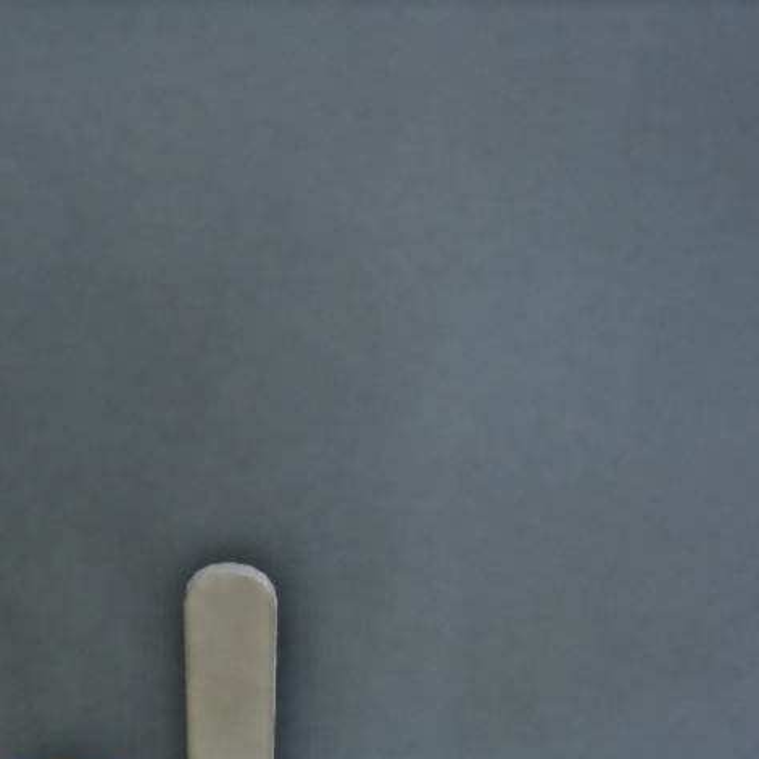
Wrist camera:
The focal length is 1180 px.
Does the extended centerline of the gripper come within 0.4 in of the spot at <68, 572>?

no

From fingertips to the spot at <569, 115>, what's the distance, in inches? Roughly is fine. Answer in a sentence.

The spot at <569, 115> is located 2 in from the end effector's fingertips.

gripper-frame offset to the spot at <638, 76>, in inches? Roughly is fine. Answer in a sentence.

In the tool frame, the spot at <638, 76> is offset from the fingertips by 1 in right, 2 in up and 0 in forward.

